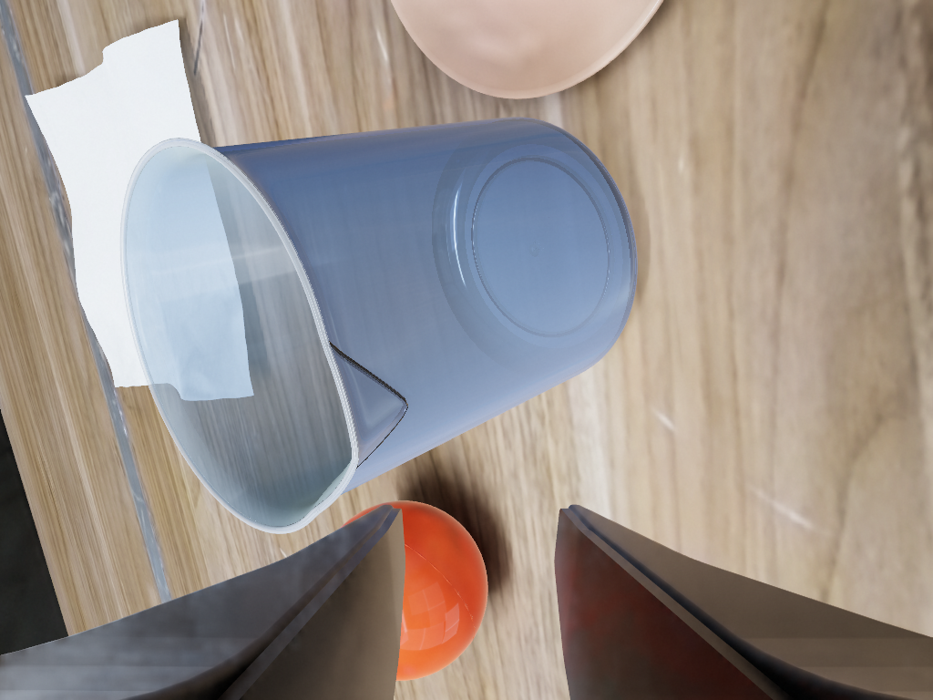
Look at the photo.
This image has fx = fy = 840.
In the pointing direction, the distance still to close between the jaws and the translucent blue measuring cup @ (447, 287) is 5 centimeters.
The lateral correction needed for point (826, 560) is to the right.
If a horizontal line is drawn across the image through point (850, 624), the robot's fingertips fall above it.
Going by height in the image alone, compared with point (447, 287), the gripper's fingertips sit lower.
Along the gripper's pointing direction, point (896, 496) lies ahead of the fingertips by 4 centimeters.
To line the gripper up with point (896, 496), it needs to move 9 centimeters right.
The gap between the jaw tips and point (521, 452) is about 14 centimeters.
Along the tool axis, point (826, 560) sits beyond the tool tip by 5 centimeters.
